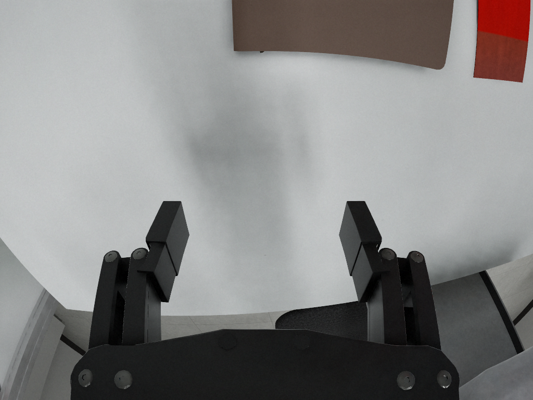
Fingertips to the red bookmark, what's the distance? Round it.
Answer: 27cm
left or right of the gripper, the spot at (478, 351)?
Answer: right
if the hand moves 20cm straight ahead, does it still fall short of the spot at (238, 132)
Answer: no
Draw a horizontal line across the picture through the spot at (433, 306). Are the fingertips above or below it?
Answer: above
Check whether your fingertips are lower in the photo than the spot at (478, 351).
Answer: no
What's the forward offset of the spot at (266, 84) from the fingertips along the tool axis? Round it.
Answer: 13cm
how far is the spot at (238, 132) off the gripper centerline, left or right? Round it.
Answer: left: 2cm
